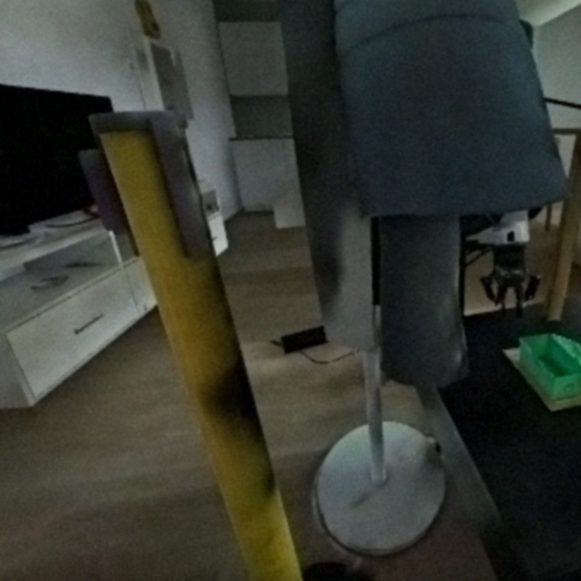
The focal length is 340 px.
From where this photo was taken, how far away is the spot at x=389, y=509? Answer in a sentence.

The spot at x=389, y=509 has a depth from the camera of 93.3 centimeters.

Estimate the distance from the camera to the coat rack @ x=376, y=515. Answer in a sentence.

The picture puts the coat rack @ x=376, y=515 at a depth of 93.6 centimeters.

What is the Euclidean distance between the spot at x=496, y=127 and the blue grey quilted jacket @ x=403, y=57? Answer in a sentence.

The straight-line distance between the spot at x=496, y=127 and the blue grey quilted jacket @ x=403, y=57 is 15.0 centimeters.

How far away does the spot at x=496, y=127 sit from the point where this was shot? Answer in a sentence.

The picture puts the spot at x=496, y=127 at a depth of 34.1 centimeters.

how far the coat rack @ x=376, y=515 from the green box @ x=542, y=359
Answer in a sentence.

The 3D distance between the coat rack @ x=376, y=515 and the green box @ x=542, y=359 comes to 57.9 centimeters.

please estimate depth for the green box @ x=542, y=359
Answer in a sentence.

The picture puts the green box @ x=542, y=359 at a depth of 69.2 centimeters.

